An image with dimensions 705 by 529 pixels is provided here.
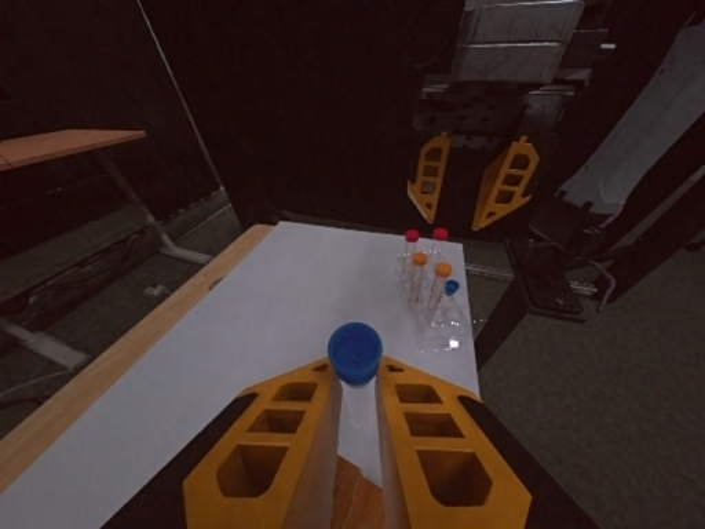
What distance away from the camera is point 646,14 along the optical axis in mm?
656

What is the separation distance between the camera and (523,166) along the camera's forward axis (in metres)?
0.153

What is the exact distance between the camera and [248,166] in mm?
1315

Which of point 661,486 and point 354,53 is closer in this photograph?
point 661,486

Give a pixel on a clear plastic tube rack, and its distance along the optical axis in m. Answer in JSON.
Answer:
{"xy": [428, 336], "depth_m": 0.293}

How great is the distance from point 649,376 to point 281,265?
140.5 cm

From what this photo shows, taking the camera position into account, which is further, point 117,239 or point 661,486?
point 117,239

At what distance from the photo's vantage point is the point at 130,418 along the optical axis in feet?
0.932

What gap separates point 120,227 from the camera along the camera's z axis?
1301 mm

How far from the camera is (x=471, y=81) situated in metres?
0.096

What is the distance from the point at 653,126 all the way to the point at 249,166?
1518 mm

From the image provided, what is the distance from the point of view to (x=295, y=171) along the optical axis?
56.37 inches

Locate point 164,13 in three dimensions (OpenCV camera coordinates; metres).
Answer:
(-0.779, -1.042, 0.897)

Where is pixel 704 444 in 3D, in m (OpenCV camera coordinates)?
(1.104, 0.564, 0.679)

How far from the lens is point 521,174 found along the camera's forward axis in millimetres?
149

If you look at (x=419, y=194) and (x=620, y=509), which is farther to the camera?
(x=620, y=509)

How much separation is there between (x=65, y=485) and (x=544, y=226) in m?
0.709

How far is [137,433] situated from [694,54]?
0.752 m
